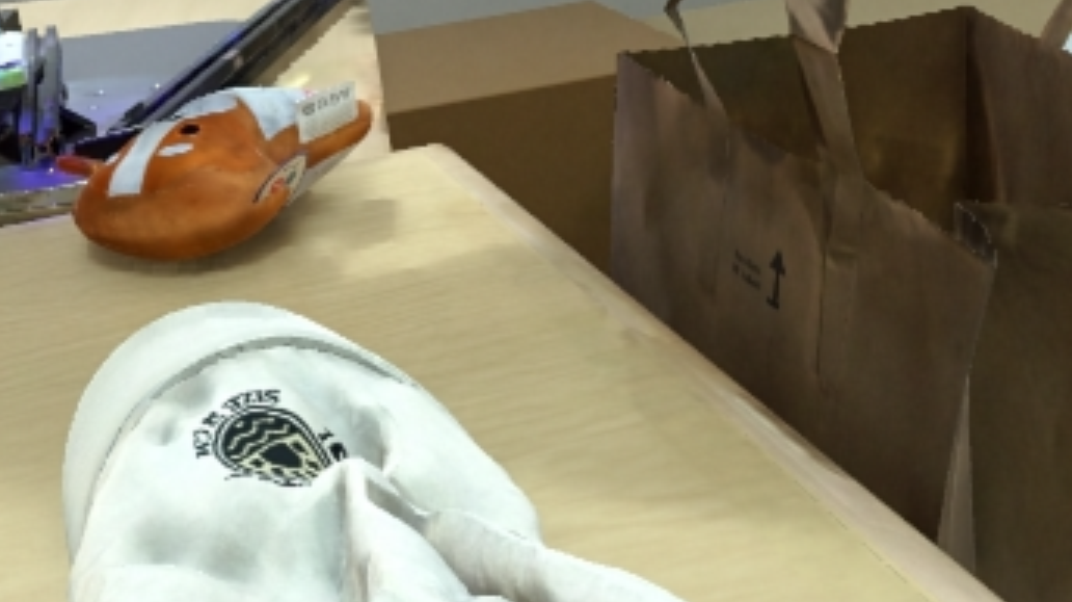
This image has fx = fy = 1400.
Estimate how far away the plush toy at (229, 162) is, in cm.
64.1
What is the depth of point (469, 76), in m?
2.053
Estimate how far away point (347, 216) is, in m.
0.665
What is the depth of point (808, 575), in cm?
37.0
